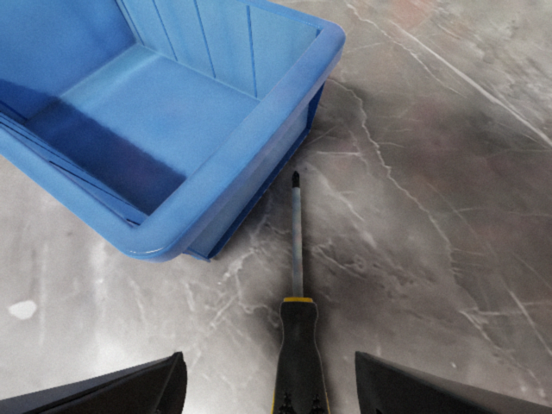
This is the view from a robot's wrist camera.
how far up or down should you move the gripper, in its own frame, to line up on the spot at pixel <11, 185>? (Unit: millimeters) 76 millimeters up
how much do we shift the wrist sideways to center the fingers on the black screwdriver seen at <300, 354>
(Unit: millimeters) 11 millimeters right
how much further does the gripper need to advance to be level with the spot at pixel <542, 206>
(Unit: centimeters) approx. 5.7 centimeters
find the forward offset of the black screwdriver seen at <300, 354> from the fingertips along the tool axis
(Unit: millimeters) approx. 21 millimeters
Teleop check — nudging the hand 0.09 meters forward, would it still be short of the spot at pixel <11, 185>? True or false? false
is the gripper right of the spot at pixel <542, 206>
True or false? false
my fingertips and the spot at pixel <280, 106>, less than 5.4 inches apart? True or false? true
